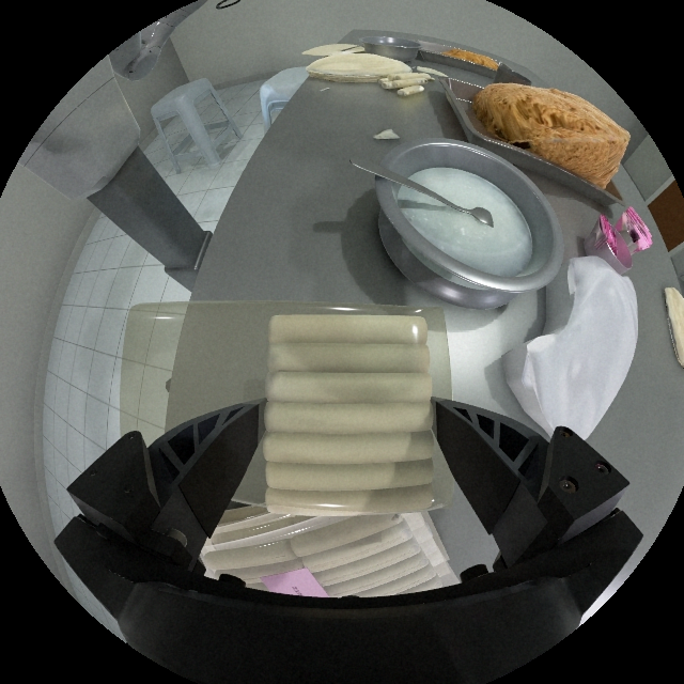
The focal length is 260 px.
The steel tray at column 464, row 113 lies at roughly 24.2 centimetres from the camera.
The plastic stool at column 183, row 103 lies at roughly 87.6 centimetres from the camera.
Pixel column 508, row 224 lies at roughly 19.9 centimetres from the camera.
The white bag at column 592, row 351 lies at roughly 13.8 centimetres from the camera.
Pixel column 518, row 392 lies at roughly 18.6 centimetres from the camera.
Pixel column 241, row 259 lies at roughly 23.8 centimetres from the camera.
